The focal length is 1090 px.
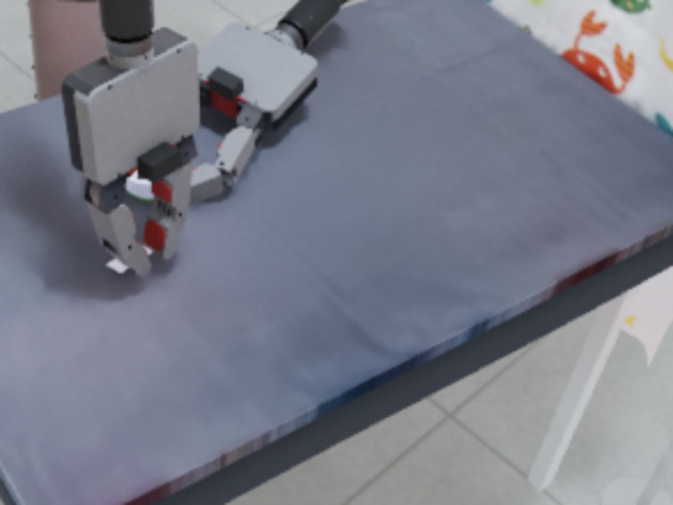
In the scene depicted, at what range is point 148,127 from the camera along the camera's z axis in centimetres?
109.0

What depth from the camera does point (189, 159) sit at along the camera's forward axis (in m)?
1.173

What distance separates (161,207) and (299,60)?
0.327 meters

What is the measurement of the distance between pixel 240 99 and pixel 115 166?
1.103ft

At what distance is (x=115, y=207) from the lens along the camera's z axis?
1114 mm

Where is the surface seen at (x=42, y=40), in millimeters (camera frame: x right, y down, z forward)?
(-411, -298, 1505)

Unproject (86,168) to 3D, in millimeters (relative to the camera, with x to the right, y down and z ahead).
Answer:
(-249, -84, 1070)

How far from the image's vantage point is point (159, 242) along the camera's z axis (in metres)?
1.215

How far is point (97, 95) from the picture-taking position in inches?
39.80

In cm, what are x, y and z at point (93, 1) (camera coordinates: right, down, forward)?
(-32.8, -34.0, 145.0)

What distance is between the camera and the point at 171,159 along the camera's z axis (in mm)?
1107

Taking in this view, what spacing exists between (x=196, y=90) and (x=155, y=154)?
0.082 m

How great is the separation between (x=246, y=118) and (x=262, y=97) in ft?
0.126

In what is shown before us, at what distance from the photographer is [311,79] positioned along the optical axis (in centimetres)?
142.3

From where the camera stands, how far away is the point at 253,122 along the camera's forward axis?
1363 millimetres

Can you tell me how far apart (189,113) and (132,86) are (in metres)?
0.101

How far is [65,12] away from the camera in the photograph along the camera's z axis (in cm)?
145.5
